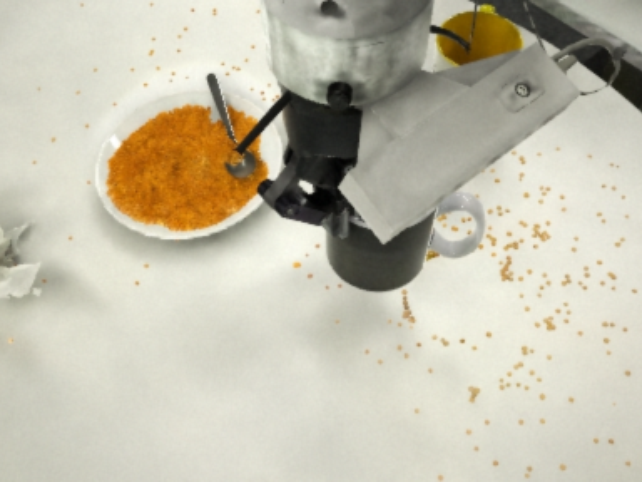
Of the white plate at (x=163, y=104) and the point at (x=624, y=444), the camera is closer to the point at (x=624, y=444).
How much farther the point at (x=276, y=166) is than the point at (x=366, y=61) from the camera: thirty-seven centimetres.
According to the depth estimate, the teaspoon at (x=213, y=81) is seventy-seven centimetres from the camera.
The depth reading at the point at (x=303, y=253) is sixty-nine centimetres.
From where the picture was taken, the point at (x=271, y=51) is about thirty-six centimetres away.
